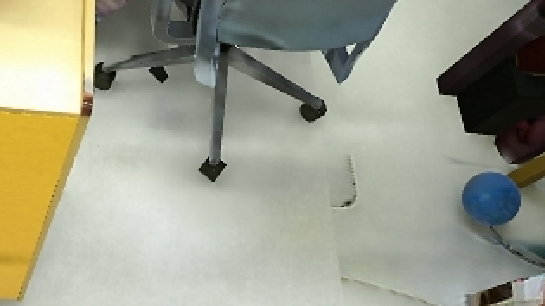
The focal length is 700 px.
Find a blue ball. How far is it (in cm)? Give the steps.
Position in the image: (499, 208)
Edge pixels: (491, 171), (491, 226)
Span in the image = 226 - 171 = 55 px
True span ≈ 16.1 cm
Depth = focal length * true span / span in the image = 700 * 16.1 / 55 = 204.9 cm
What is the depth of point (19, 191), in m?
1.003
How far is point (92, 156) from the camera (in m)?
1.874
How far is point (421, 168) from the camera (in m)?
2.169
